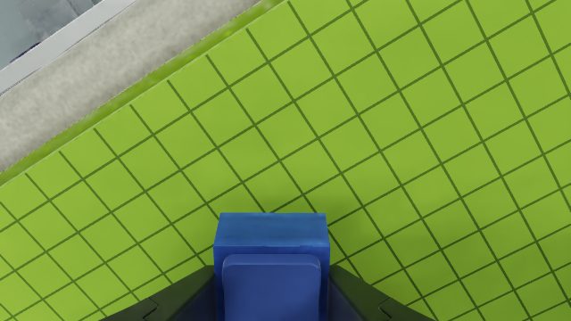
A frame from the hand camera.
Query: Estimate the real-world distance between the surface at (x=467, y=95) and the surface at (x=391, y=62). No need to be exact.
Result: 1 inch.
Query: Estimate the real-world distance between the surface at (x=47, y=242) and the surface at (x=532, y=97).
a) 4 inches b) 7 inches
Result: b) 7 inches
Query: Estimate the real-world distance between the surface at (x=169, y=297) and the surface at (x=445, y=207).
a) 1 inch b) 10 inches c) 5 inches d) 2 inches
Result: c) 5 inches
Query: i need the depth for the surface at (x=161, y=4)
a) 7 inches b) 14 inches c) 4 inches d) 2 inches
Result: a) 7 inches
Query: Can you tell how far the surface at (x=47, y=242) is from the camera?
a) 9 inches b) 4 inches
Result: a) 9 inches
